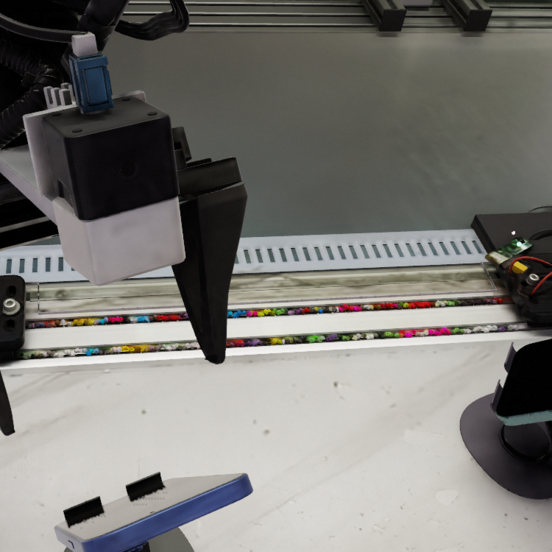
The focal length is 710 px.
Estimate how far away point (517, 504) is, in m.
0.483
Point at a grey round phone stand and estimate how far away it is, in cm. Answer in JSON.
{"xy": [533, 463], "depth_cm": 50.4}
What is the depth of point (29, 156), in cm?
25.4
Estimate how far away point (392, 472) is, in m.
0.494
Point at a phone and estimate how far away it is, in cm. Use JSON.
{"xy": [189, 494], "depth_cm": 29.1}
